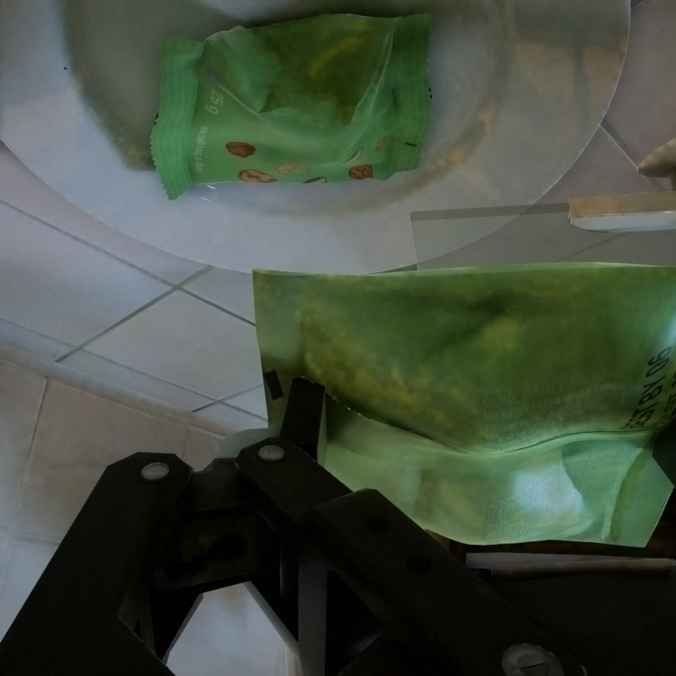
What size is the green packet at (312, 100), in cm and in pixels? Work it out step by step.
True span ≈ 9.0 cm
Opposite edges: (156, 115), (431, 89)
Apparent span = √((431 - 156)² + (115 - 89)²) = 276 px
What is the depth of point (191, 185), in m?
0.272
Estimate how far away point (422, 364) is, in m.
0.134
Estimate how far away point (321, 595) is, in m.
0.097
